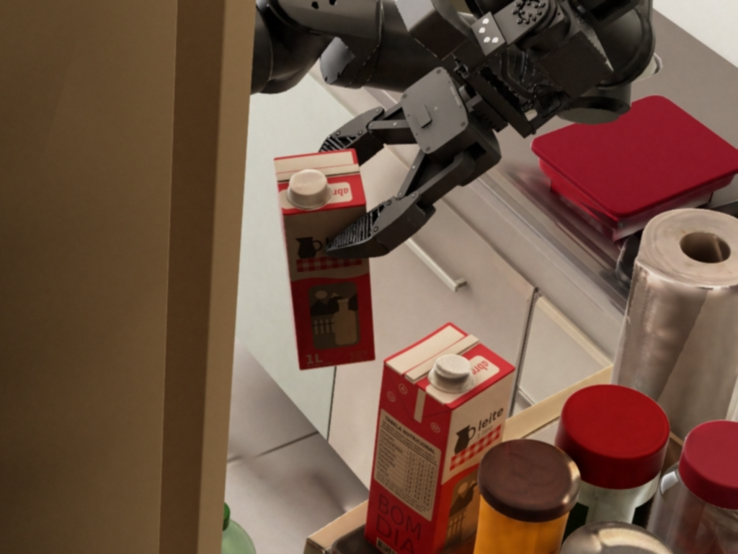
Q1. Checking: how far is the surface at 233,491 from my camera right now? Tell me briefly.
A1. About 3.11 m.

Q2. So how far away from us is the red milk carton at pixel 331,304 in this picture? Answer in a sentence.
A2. It's roughly 1.64 m from the lens.

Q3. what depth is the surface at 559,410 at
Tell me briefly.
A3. Depth: 1.69 m.

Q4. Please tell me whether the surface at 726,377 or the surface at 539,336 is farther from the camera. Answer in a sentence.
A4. The surface at 539,336 is farther.

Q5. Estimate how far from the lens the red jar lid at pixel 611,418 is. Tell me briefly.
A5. Depth: 1.43 m.

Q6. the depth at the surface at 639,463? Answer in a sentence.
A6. The depth is 1.41 m.

